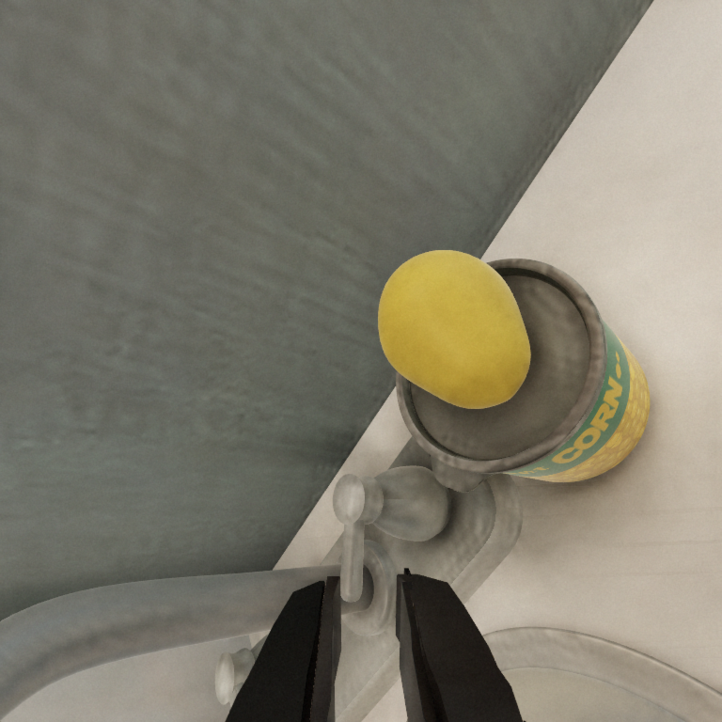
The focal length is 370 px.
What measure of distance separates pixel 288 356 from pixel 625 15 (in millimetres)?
211

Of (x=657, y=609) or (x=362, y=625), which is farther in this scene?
(x=362, y=625)

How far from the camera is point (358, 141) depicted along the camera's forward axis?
0.447ft

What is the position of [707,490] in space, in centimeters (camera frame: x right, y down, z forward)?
(10.1, 3.8, 10.8)

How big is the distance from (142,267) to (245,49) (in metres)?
0.074

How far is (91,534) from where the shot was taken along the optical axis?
0.169m

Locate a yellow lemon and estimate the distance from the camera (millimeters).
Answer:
(447, 335), 80 millimeters

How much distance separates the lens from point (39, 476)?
0.144 m

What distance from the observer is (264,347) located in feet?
0.530

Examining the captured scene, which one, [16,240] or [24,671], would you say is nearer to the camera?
[24,671]

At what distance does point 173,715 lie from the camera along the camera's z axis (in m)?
0.189

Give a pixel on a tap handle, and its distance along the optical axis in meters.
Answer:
(391, 510), 0.132 meters

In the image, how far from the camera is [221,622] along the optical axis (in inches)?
4.45

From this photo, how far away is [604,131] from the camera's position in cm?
16.2

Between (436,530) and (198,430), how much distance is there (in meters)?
0.111

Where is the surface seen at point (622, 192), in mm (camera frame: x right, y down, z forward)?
(106, -68, 149)

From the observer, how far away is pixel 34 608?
0.089 metres

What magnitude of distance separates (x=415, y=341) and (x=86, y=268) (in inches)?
4.27

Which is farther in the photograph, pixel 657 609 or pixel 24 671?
pixel 657 609
